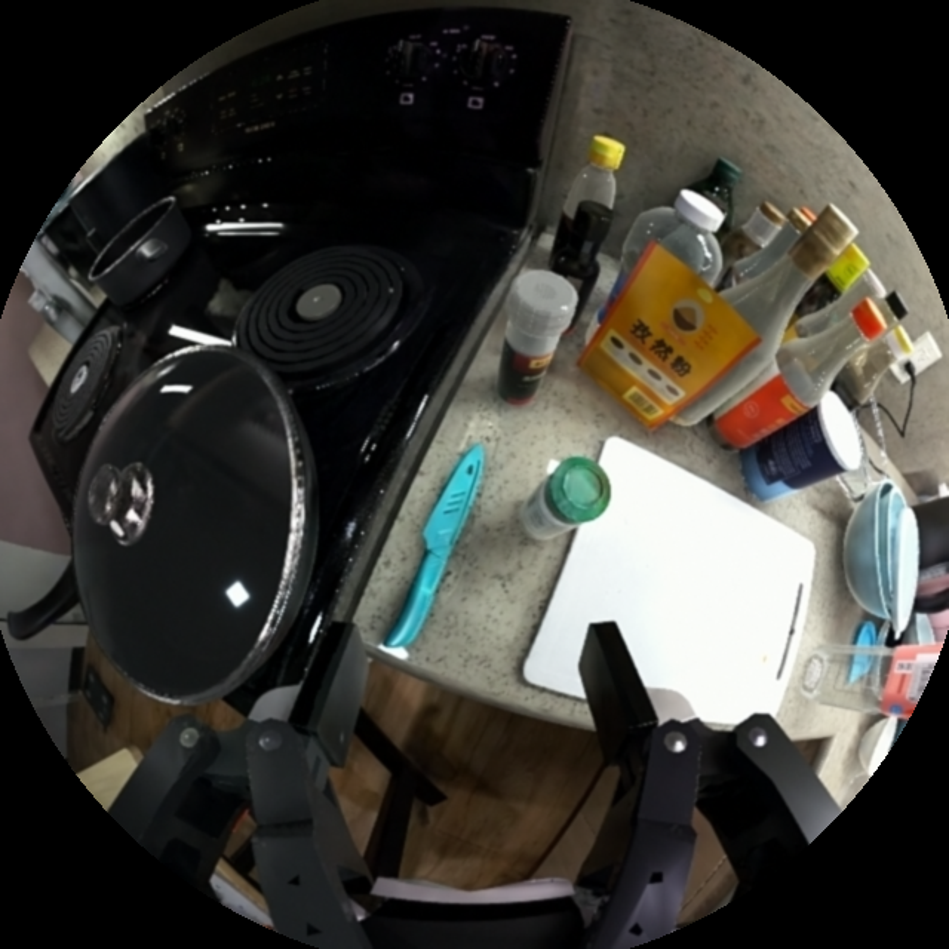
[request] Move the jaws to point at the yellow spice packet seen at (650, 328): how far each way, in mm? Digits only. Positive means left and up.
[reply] (-154, 117)
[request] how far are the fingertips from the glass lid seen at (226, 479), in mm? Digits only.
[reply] 164
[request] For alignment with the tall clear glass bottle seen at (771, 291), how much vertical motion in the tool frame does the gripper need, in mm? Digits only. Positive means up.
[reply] 158
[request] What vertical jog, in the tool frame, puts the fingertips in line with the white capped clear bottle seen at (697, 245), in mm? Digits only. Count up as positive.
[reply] 186
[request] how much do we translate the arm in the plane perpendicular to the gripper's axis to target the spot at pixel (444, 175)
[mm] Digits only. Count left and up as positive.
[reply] (35, 315)
